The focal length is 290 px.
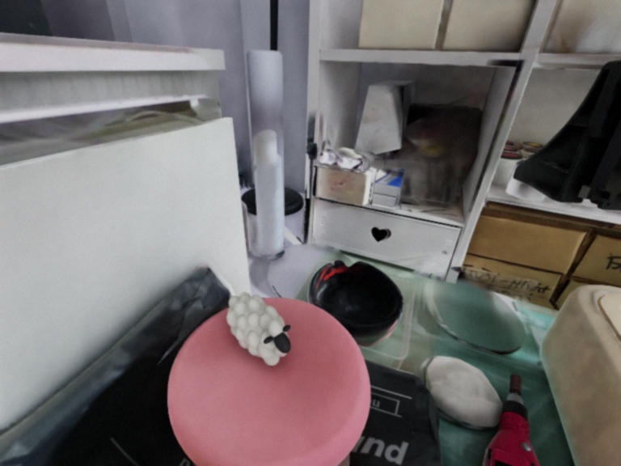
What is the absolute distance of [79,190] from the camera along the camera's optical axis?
0.141 meters

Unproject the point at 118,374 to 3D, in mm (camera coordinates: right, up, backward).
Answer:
(-117, -86, -180)

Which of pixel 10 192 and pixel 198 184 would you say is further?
pixel 198 184

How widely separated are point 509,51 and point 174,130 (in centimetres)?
31.1

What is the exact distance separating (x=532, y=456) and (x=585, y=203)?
260mm

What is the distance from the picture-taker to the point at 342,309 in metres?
0.333

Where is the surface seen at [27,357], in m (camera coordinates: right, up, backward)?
(-0.130, -0.057, -0.135)

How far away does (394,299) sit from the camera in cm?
30.6

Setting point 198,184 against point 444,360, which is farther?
point 444,360

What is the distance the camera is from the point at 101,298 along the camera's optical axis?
0.163 meters

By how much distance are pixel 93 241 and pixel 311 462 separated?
5.85 inches

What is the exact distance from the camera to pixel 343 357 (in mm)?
170

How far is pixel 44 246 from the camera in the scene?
0.434ft

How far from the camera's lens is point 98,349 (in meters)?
0.167

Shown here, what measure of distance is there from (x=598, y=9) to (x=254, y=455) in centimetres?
40.5

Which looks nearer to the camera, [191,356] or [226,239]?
[191,356]

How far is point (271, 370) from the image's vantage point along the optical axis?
0.161 meters

